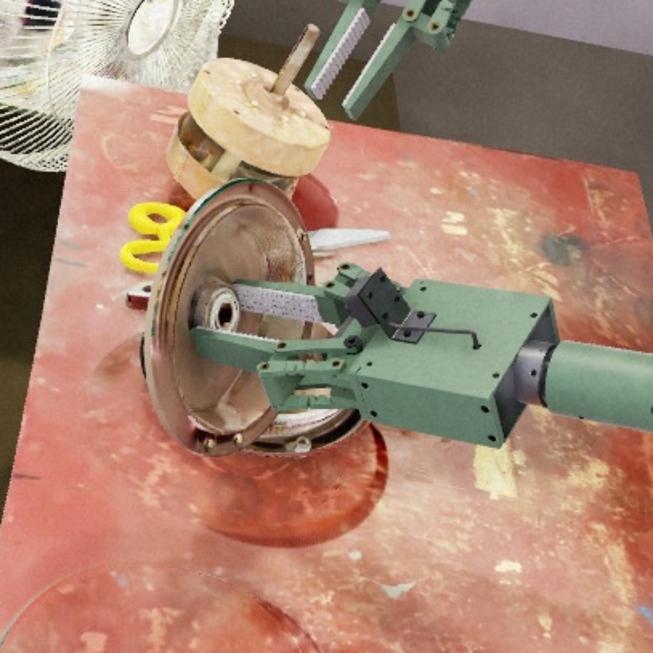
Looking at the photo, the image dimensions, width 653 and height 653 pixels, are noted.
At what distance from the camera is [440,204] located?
51.07 inches

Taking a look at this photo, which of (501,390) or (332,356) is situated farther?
(332,356)

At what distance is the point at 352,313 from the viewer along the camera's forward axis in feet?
2.557

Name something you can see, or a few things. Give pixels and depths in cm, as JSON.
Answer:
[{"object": "white wire fan guard", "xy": [124, 66], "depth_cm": 149.1}, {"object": "yellow handled shears", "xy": [164, 230], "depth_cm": 114.8}, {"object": "motor assembly", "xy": [259, 122], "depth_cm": 113.1}]

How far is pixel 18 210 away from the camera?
2.299 metres

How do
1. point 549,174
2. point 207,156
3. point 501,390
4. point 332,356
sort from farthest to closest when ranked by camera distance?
point 549,174 → point 207,156 → point 332,356 → point 501,390

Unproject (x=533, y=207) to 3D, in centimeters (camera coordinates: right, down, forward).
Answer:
(21.4, -12.3, 133.1)

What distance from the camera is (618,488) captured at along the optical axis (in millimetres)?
1055

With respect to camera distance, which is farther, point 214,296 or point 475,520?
point 475,520

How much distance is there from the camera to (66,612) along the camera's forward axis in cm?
85.4

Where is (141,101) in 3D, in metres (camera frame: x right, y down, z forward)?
(-0.187, -0.228, 1.311)

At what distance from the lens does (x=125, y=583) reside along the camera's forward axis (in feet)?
2.890

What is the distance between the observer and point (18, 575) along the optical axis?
34.12 inches

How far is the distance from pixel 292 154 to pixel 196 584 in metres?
0.416

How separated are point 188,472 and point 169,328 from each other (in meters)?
0.198

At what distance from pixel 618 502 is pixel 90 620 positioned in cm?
43.7

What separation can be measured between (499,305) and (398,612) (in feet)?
0.857

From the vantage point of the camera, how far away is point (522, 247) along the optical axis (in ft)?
4.180
